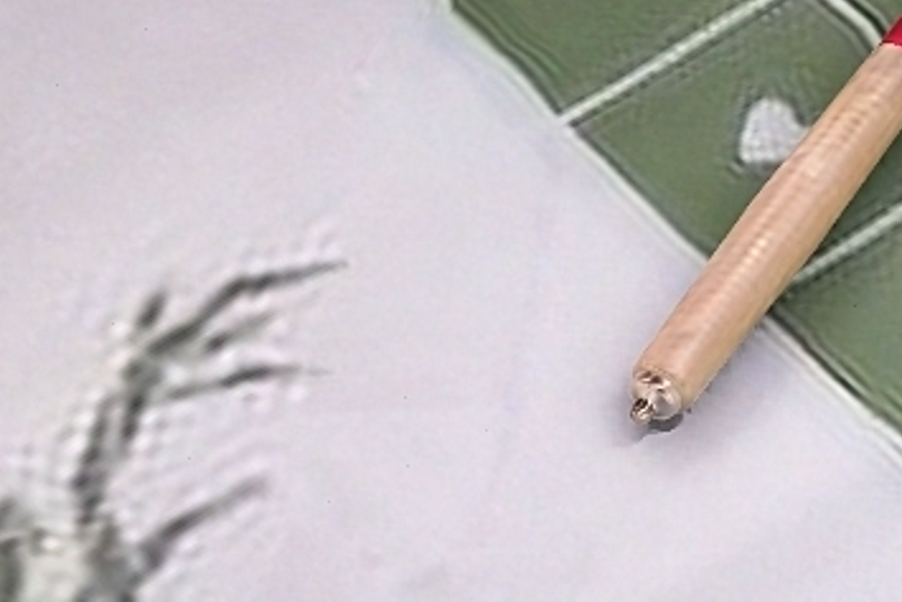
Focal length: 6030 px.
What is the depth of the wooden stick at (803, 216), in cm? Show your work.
Actual size ≈ 1.2 cm
Endpoints: (764, 186), (826, 233)
Apparent size = √((826 − 764)² + (233 − 186)²) = 78 px
Distance = focal length × actual size / apparent size = 6030 × 1.2 / 78 = 92.8 cm
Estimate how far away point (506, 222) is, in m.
0.933
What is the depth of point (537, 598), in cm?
88.4
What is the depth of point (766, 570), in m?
0.889
